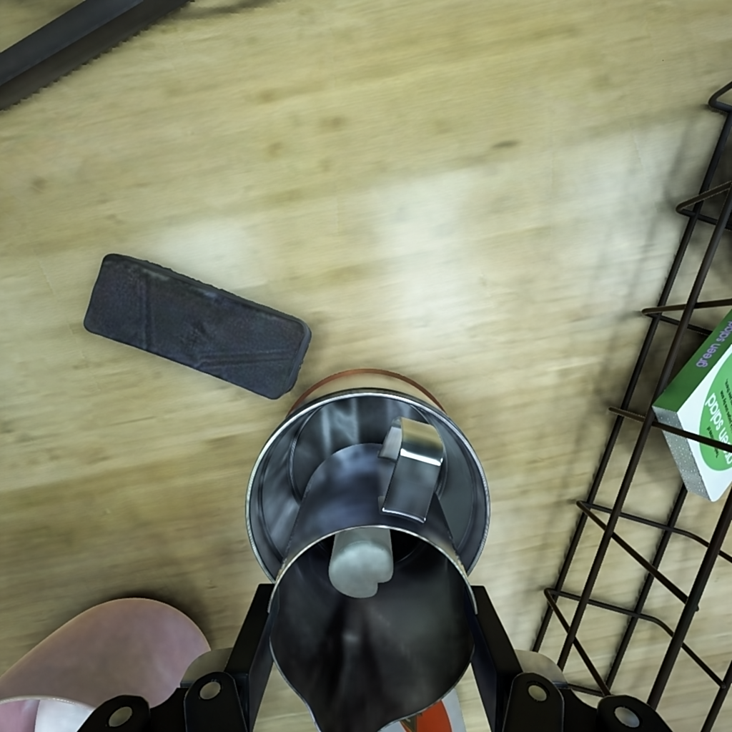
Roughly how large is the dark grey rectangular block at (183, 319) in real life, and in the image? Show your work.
True span ≈ 12.7 cm
Opposite edges: (93, 286), (301, 363)
Apparent span = √((301 − 93)² + (363 − 286)²) = 222 px
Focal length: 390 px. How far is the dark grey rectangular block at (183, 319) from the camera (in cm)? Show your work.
Distance = focal length × true span / apparent span = 390 × 12.7 / 222 = 22.3 cm
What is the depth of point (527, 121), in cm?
24.4
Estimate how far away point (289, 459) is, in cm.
23.8
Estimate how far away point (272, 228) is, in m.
0.25
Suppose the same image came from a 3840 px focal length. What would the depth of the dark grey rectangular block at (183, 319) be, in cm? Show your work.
Distance = focal length × true span / apparent span = 3840 × 12.7 / 222 = 219.7 cm
